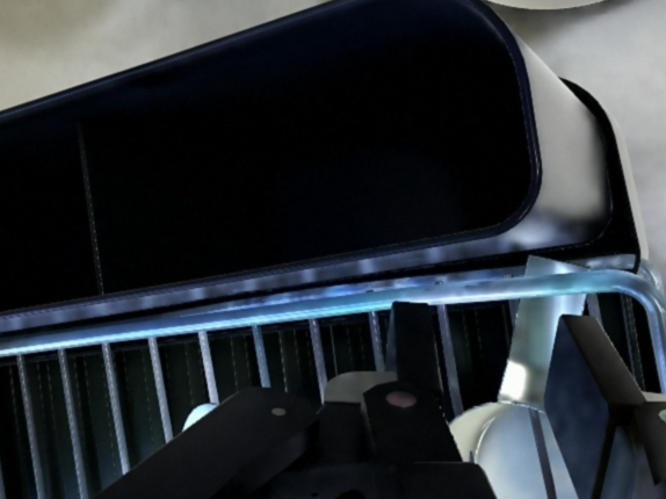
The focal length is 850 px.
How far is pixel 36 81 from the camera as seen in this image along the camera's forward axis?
500mm

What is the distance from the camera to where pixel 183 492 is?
100mm

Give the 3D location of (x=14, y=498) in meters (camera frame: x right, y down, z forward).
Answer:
(-0.152, 0.119, 0.404)

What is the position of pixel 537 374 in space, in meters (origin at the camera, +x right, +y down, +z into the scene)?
(0.059, 0.036, 0.242)

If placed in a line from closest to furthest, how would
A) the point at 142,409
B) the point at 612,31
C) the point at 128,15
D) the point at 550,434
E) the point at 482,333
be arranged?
the point at 550,434 → the point at 482,333 → the point at 612,31 → the point at 142,409 → the point at 128,15

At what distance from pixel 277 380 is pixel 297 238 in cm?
6.0

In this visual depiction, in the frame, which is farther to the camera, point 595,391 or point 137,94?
point 137,94

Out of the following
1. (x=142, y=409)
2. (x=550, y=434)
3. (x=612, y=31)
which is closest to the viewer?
(x=550, y=434)

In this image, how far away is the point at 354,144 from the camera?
0.318 metres

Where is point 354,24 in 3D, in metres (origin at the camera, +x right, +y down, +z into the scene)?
(0.005, -0.054, 0.207)

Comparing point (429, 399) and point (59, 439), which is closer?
point (429, 399)

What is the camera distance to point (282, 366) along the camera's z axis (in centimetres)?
34.3

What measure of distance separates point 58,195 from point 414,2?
21.9 cm

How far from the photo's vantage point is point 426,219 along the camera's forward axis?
0.304m

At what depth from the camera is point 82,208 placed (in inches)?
15.01

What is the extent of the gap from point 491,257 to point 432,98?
5.6 cm

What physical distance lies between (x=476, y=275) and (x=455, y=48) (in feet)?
0.263

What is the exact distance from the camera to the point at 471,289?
0.203 m

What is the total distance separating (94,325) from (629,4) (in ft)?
0.851

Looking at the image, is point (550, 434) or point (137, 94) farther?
point (550, 434)

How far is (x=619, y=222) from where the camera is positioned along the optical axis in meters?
0.273

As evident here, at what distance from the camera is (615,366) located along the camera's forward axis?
0.475 ft

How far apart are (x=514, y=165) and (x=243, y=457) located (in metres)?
0.204
